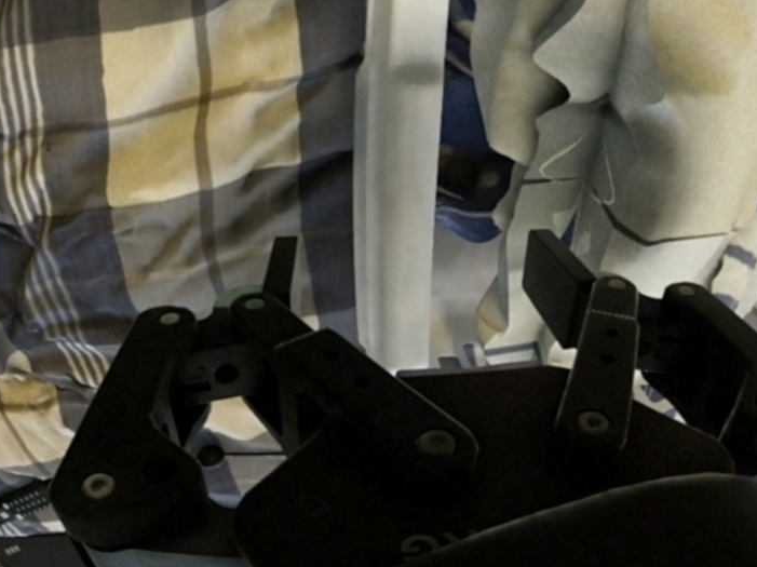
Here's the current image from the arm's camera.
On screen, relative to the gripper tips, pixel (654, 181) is higher.
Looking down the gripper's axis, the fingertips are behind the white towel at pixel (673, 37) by 0.03 metres.
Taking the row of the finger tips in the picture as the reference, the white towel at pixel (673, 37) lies above it.
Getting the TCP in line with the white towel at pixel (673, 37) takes 0.11 metres right and 0.07 metres up.
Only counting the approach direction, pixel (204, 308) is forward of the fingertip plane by 0.26 metres.
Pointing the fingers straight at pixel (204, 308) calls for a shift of 0.14 metres left and 0.18 metres down.
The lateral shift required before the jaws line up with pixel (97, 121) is 0.20 metres left.
